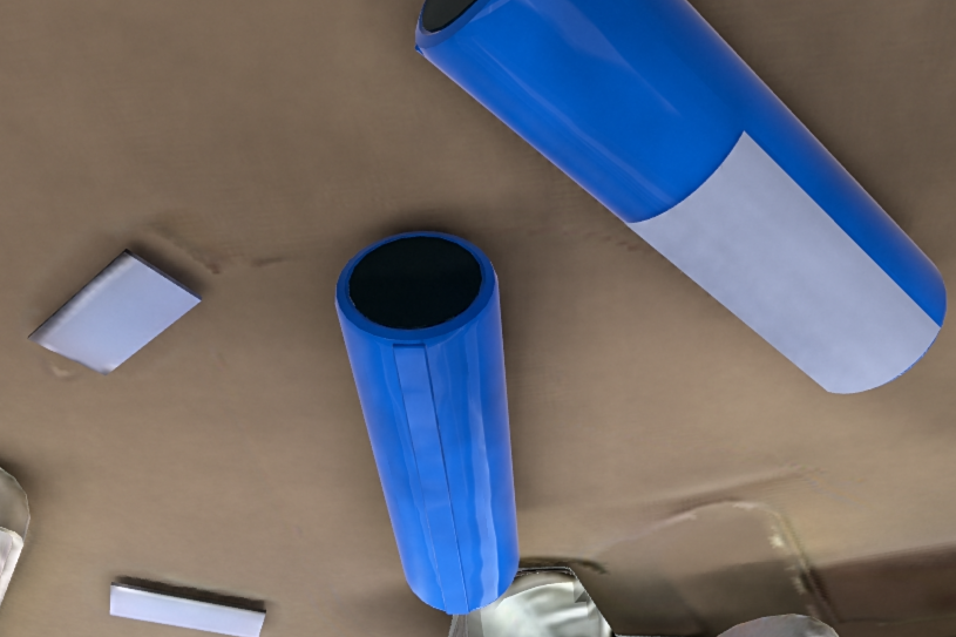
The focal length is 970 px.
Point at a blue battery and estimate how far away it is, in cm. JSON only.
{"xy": [390, 312], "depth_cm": 12.6}
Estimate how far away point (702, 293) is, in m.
0.148
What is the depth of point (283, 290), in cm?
14.8
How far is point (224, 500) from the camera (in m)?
0.191
